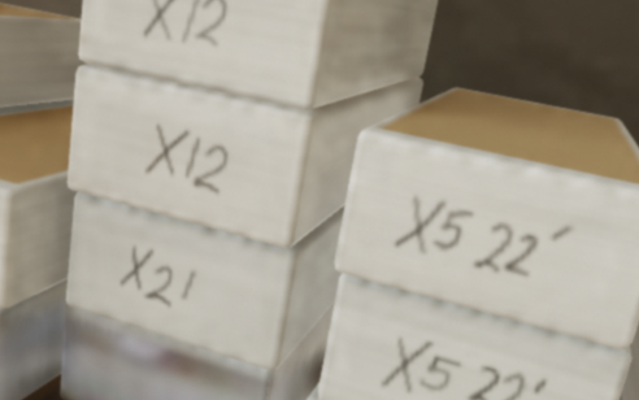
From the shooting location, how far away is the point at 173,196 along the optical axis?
0.771 ft

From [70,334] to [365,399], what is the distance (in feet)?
0.413

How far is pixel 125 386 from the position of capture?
0.266 metres

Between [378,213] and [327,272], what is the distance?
0.076 meters

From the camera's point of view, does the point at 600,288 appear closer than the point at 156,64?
Yes

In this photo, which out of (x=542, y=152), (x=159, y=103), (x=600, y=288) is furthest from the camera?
(x=159, y=103)

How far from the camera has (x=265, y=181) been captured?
0.731 ft

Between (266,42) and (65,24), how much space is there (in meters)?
0.214

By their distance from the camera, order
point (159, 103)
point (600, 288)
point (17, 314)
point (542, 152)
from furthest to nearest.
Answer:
1. point (17, 314)
2. point (159, 103)
3. point (542, 152)
4. point (600, 288)

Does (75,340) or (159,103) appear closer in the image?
(159,103)

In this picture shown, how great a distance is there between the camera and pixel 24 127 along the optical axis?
1.058 feet

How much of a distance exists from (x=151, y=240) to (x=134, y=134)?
1.51 inches

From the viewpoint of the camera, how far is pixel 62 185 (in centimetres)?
26.1

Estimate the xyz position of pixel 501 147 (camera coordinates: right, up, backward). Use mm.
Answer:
(57, 16, -208)

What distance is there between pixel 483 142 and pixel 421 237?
38 millimetres

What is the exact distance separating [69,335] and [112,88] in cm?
10.2

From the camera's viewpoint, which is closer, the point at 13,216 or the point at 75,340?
the point at 13,216

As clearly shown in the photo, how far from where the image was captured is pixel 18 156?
27.7 centimetres

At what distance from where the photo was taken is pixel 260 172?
8.78 inches

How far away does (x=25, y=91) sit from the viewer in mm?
367

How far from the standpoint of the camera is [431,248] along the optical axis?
0.199 metres

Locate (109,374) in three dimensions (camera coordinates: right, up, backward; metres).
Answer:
(-0.083, -0.069, -0.267)

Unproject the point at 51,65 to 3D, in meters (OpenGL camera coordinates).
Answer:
(-0.149, 0.074, -0.381)
